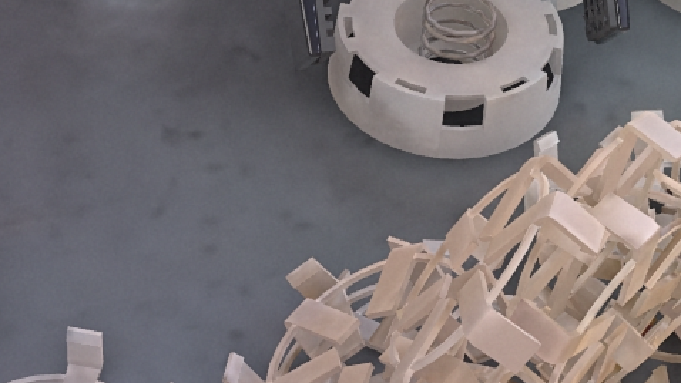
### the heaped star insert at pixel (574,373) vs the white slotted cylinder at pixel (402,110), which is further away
Of the two, the heaped star insert at pixel (574,373) and the white slotted cylinder at pixel (402,110), the farther is the white slotted cylinder.

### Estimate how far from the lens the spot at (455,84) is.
The spot at (455,84) sits 0.70 m from the camera.

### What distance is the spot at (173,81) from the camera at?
In camera coordinates, the spot at (173,81) has a depth of 0.72 m.

